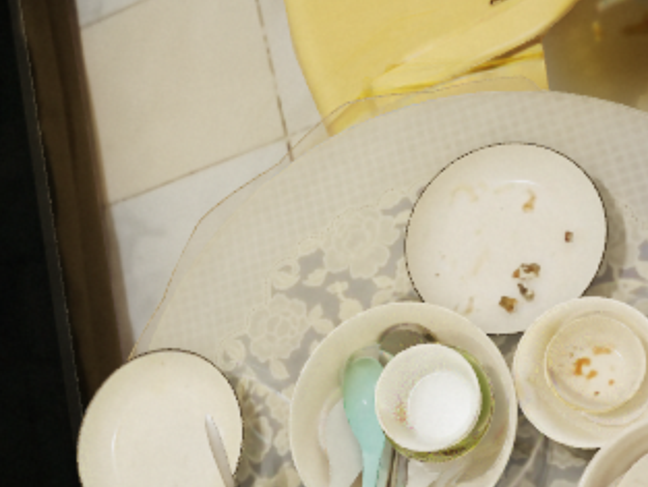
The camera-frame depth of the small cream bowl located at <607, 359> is 1.034 m.
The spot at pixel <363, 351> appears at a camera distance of 1.116 m.
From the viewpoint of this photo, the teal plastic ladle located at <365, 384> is 1.107 m away.
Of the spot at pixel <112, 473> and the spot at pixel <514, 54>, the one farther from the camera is the spot at pixel <514, 54>.
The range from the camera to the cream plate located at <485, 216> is 1.133 m.
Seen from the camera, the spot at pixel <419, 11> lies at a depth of 1.649 m.
